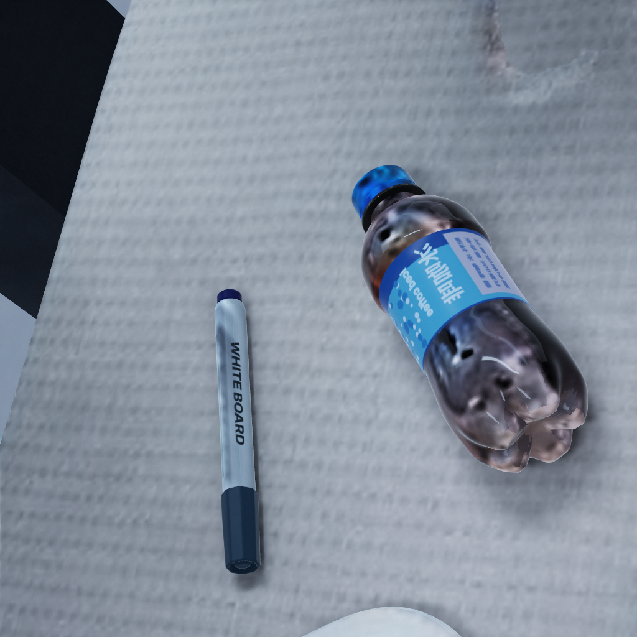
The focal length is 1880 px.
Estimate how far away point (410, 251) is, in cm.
77.7
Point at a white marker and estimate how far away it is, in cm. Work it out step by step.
Location: (230, 407)
Endpoints: (218, 391), (250, 389)
Apparent size = √((250 − 218)² + (391 − 389)²) = 32 px
Physical size ≈ 1.4 cm
Distance = focal length × physical size ÷ apparent size = 1880 × 1.4 ÷ 32 = 82.2 cm
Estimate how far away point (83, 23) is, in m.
1.156
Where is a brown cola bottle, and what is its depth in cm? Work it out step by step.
Location: (498, 395)
Endpoints: (416, 360), (520, 291)
Apparent size = √((520 − 416)² + (360 − 291)²) = 125 px
Physical size ≈ 5.1 cm
Distance = focal length × physical size ÷ apparent size = 1880 × 5.1 ÷ 125 = 76.7 cm
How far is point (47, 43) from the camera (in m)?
1.129
